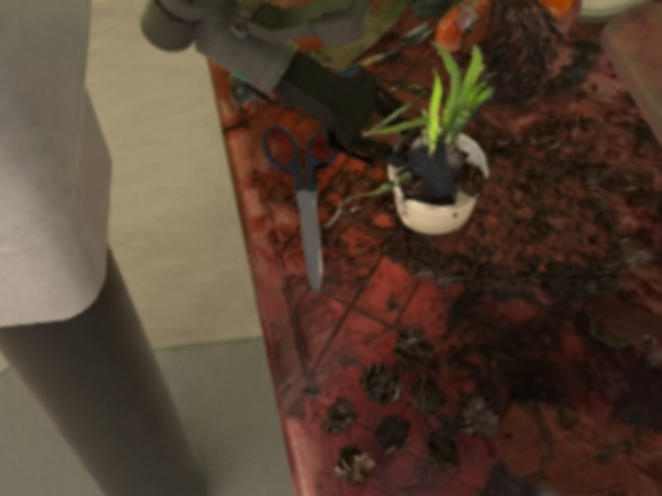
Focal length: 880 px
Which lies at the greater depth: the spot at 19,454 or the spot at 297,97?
spot at 19,454
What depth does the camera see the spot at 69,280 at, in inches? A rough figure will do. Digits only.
26
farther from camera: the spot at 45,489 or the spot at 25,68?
spot at 45,489
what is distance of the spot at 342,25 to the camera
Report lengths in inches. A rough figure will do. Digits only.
29
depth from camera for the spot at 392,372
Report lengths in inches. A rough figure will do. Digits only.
33
